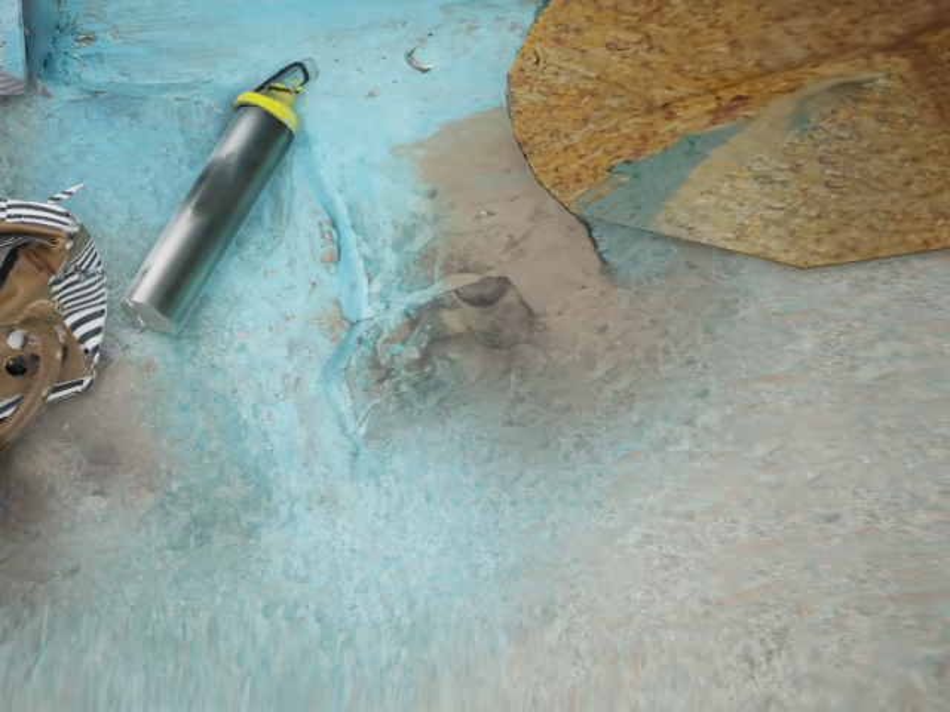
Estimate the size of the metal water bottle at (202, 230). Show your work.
Real size ~ 26.5 cm
Endpoints: (143, 326), (273, 115)
Size in pixels = sqrt((273 - 143)**2 + (326 - 115)**2) = 248 px
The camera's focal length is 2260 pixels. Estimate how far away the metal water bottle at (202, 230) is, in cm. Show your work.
Distance = focal length * real size / size in pixels = 2260 * 26.5 / 248 = 241.5 cm
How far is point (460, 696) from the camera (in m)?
2.26
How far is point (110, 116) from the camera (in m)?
2.48
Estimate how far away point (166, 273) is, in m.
2.36
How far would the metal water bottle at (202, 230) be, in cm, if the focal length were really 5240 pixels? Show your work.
Distance = focal length * real size / size in pixels = 5240 * 26.5 / 248 = 559.9 cm
